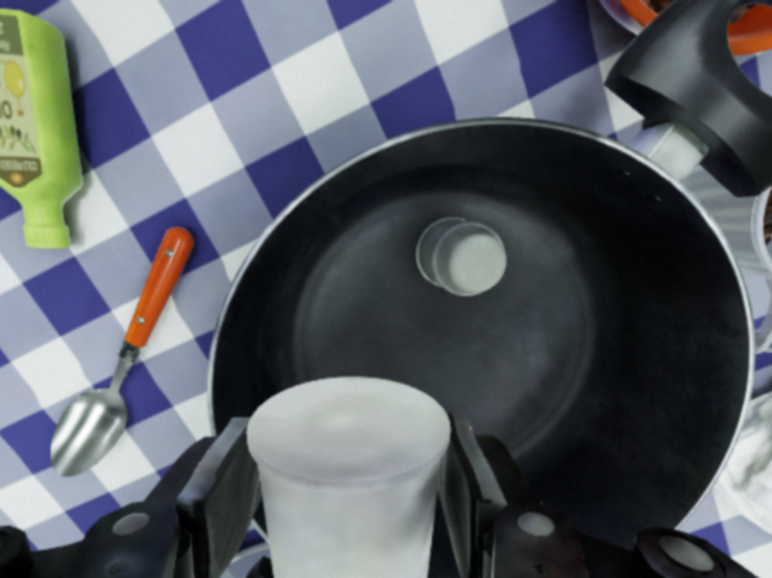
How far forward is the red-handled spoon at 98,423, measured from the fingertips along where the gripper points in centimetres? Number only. 17.1
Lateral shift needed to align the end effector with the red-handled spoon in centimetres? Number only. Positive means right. -19.7
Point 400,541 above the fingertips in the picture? no
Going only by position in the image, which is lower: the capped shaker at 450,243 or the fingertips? the fingertips
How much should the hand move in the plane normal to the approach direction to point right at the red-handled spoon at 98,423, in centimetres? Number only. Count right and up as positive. (-19.7, -8.0)
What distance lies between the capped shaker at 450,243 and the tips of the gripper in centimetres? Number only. 12.7
